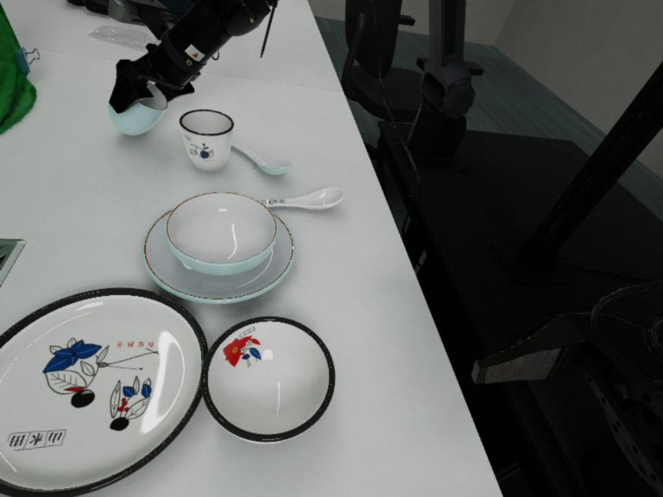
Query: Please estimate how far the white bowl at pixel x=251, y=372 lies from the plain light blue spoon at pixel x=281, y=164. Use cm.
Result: 36.2 cm
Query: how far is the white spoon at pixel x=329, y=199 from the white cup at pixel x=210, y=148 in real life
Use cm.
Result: 19.0 cm
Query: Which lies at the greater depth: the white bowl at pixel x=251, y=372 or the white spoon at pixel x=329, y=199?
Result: The white spoon
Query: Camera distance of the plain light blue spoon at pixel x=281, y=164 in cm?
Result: 62.2 cm
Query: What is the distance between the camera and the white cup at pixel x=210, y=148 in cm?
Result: 55.4 cm
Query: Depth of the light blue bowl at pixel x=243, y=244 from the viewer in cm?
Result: 48.3 cm
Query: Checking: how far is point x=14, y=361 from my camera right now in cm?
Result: 33.5 cm
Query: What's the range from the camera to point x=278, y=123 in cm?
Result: 74.7 cm
